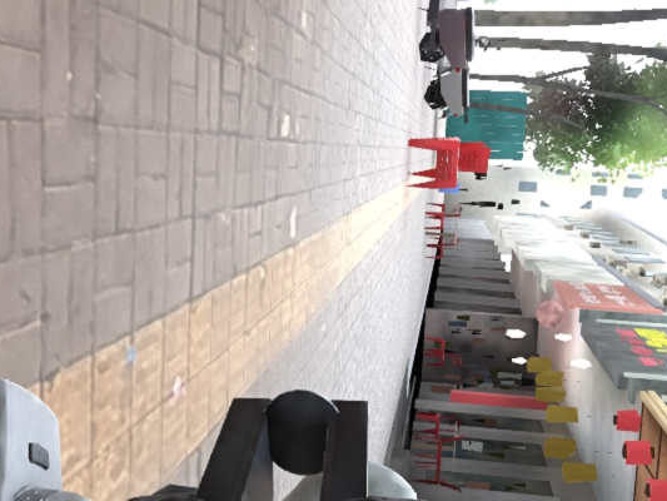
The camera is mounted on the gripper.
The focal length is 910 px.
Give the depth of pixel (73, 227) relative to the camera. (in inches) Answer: It's 58.8 in away.
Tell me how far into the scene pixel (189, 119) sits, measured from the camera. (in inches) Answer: 82.8 in or so.
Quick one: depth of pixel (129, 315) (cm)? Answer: Looks like 178.8 cm.
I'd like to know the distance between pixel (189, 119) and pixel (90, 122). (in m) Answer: Looks like 0.577 m.
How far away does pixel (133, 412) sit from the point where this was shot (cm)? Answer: 184.8 cm from the camera.
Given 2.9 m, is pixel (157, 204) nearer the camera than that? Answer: yep
